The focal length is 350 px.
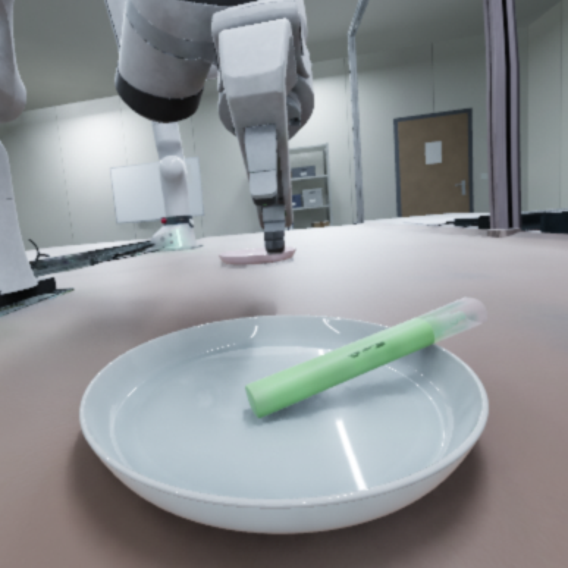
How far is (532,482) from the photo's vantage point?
0.476 feet

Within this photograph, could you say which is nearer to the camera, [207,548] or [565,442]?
[207,548]

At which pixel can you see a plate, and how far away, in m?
(237,259), 0.759 m

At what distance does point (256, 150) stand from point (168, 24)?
16.0 cm

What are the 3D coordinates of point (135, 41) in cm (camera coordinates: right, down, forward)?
(-14.2, -22.8, 29.7)

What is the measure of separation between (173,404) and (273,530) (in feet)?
0.314

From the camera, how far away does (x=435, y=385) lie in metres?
0.198

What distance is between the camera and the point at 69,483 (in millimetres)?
135

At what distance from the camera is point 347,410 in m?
0.180

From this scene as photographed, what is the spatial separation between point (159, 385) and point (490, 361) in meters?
0.201

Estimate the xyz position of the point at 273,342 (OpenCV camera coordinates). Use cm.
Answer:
(-1.3, 4.3, 27.0)

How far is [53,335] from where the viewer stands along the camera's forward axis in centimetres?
32.7

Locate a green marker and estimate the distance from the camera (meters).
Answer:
(377,347), 0.191 meters

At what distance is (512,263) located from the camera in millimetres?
588

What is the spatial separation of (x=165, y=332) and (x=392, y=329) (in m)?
0.210

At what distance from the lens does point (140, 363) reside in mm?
215

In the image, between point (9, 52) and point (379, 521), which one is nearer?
point (379, 521)

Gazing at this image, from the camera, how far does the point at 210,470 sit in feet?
0.451

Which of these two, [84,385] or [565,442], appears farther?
[84,385]
